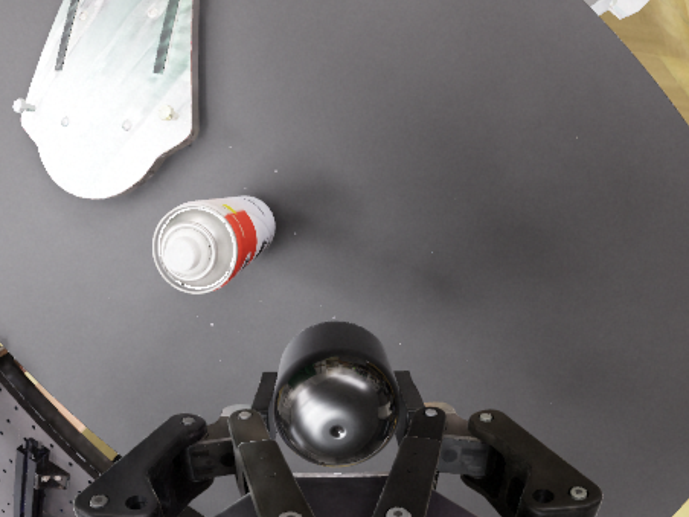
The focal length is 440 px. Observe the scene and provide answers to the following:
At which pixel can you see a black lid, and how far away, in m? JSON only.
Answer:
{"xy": [349, 368], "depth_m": 0.154}

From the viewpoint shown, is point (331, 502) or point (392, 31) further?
point (392, 31)

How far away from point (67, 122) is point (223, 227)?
23.7cm

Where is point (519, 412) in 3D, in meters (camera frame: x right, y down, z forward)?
(0.179, 0.158, 0.404)

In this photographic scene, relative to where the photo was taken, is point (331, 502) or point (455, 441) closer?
point (331, 502)

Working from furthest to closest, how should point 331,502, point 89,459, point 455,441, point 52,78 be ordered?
point 89,459 → point 52,78 → point 455,441 → point 331,502

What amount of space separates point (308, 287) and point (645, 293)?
0.352 metres

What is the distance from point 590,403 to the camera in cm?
40.5

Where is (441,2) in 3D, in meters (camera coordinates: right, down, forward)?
(0.089, -0.229, 0.338)

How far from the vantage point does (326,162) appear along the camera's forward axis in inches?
14.21

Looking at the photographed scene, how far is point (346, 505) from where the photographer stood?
99 mm

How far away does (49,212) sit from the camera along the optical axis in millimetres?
362

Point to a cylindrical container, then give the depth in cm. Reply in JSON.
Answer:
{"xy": [220, 240], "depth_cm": 22.5}

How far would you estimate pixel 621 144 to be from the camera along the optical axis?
361 millimetres

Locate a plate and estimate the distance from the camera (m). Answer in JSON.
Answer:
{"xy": [95, 60], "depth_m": 0.320}

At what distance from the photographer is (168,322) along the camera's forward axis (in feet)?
1.252

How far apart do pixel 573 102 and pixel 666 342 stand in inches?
11.35

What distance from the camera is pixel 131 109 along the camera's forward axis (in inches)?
12.96

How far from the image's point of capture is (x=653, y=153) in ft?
1.191

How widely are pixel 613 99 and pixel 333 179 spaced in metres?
0.290
